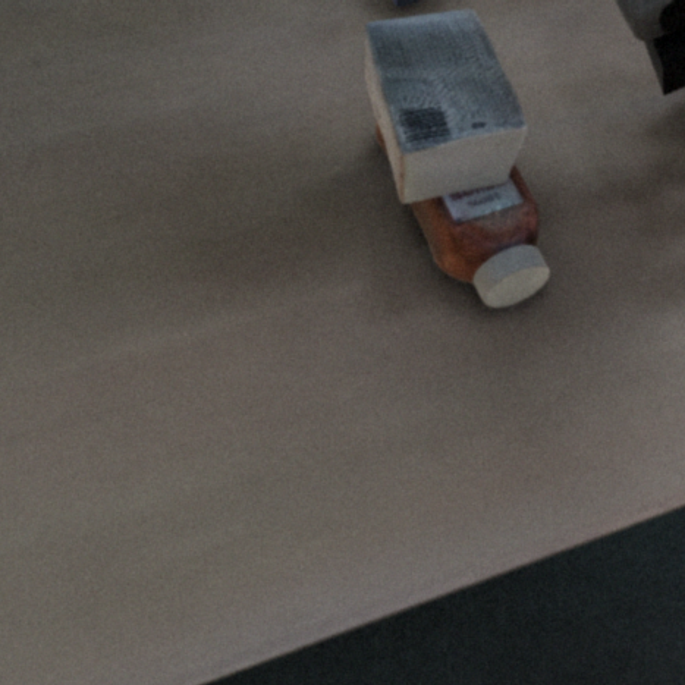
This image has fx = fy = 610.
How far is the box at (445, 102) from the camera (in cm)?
35.2
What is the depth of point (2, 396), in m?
0.34
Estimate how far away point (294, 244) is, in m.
0.39
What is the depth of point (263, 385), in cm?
34.6
